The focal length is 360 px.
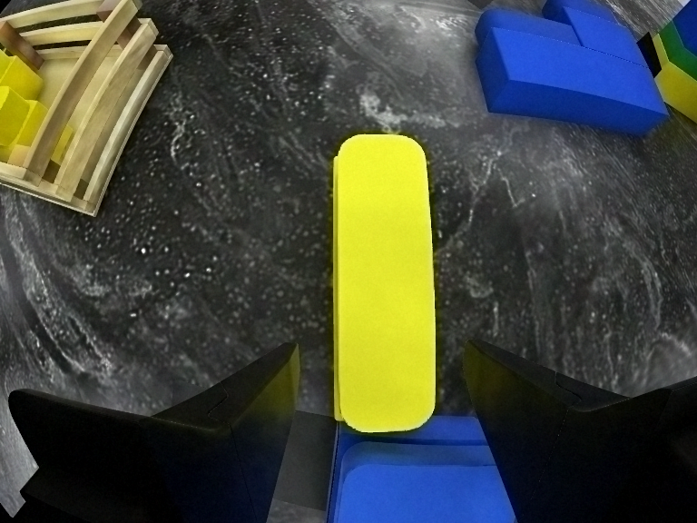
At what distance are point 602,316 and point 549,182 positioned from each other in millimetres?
79

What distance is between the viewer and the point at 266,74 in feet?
0.587

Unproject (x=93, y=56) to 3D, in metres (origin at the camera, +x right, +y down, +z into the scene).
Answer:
(-0.121, -0.097, 0.120)

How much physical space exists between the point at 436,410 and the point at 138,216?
0.578 ft

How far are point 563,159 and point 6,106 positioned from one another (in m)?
0.308

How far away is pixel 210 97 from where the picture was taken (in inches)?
6.93

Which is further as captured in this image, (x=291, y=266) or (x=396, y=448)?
(x=291, y=266)

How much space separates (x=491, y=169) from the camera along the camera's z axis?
171mm

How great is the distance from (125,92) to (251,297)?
0.502 ft

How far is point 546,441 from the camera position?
0.059m

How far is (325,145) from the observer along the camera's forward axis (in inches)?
6.75

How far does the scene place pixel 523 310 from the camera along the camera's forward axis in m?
0.159

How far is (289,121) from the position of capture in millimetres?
174

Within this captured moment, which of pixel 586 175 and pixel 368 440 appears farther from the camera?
pixel 586 175

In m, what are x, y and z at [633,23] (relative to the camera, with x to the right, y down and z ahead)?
(0.267, -0.223, 0.204)

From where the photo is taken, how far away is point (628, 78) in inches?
5.96

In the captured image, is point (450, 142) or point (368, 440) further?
point (450, 142)
